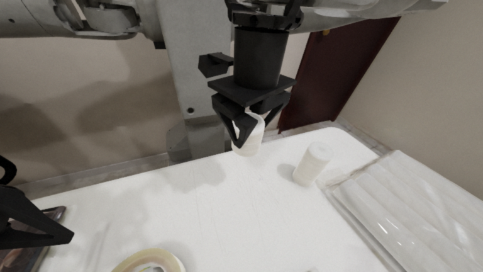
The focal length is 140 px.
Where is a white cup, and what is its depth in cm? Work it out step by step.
Location: (249, 152)
Edge pixels: (232, 148), (259, 147)
Size in the image = √((259 − 232)² + (148 − 147)²) = 27 px
True size ≈ 4.8 cm
Distance = focal length × true size / size in the image = 140 × 4.8 / 27 = 24.9 cm
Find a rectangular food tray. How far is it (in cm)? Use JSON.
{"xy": [34, 257], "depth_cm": 22.1}
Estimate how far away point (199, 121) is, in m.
0.623
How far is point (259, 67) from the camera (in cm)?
14.7
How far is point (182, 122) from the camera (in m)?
1.014
